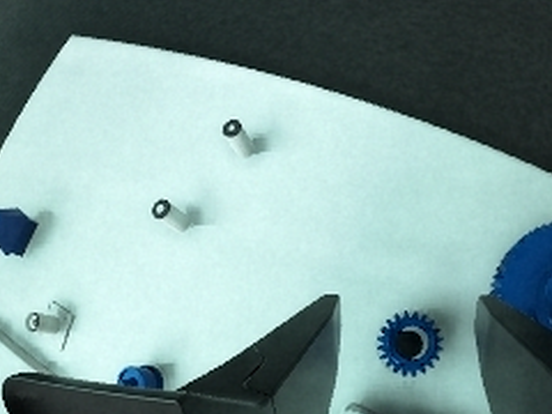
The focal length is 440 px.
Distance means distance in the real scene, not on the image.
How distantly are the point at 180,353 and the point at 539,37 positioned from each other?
216 mm

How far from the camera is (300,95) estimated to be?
0.185 m

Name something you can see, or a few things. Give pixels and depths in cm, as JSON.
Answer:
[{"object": "small blue gear", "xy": [417, 362], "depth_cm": 12.0}, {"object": "small blue block", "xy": [12, 224], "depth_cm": 18.3}]

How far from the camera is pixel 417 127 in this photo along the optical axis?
168mm

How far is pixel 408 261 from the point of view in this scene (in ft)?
0.495

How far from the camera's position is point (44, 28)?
268 millimetres

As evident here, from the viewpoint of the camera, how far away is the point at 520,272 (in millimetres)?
130

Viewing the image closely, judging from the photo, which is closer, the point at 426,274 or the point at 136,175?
the point at 426,274

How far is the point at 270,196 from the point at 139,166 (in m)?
0.065

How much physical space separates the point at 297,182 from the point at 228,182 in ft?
0.094

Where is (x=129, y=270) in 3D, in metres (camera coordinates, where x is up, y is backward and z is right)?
(-0.024, -0.177, -0.062)

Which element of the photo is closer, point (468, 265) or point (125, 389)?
point (125, 389)

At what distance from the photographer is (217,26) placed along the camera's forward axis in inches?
8.71

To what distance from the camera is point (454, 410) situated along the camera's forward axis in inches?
5.08

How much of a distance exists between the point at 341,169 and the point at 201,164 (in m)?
0.059

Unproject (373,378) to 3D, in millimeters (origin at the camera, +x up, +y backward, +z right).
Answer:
(-59, -140, 33)

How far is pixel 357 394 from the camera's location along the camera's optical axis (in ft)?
0.457
